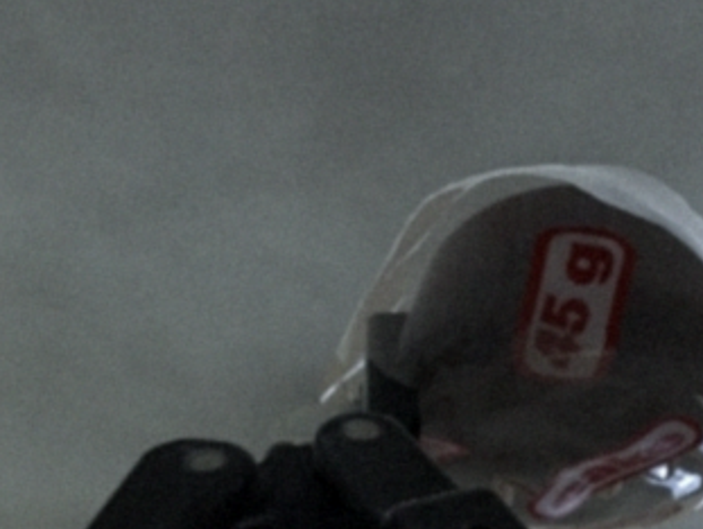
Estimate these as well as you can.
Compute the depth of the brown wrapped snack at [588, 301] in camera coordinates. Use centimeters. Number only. 12.7
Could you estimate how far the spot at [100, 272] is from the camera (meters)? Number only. 0.223
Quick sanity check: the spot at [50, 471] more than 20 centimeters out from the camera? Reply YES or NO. YES.
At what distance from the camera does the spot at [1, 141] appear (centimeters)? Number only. 19.5
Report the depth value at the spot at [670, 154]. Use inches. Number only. 7.9
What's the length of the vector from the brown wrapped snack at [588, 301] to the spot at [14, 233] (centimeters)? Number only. 13.2
